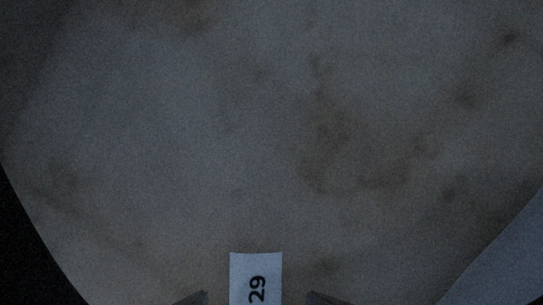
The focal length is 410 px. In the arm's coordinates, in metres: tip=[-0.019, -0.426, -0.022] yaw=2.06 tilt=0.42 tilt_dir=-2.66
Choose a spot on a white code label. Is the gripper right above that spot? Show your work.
White code label: at (249, 299)
Where the gripper would land: (254, 283)
Error right in the image ≈ -0.002 m
Error up in the image ≈ -0.006 m
Image right, in the arm's axes = (cos(yaw), sin(yaw)) = (cos(2.06), sin(2.06)) = (-0.470, 0.883)
Image up, in the arm's axes = (-sin(yaw), cos(yaw)) = (-0.883, -0.470)
Move = error right × image right + error up × image up = -0.002 × (-0.470, 0.883) + (-0.006) × (-0.883, -0.470) = (0.006, 0.001) m
Goal = tip + move = (-0.019, -0.426) + (0.006, 0.001) = (-0.013, -0.425) m
Length of the move = √(0.006² + 0.001²) = 0.006 m
Lined up (within 0.02 m)? 0.006 < 0.02, so yes
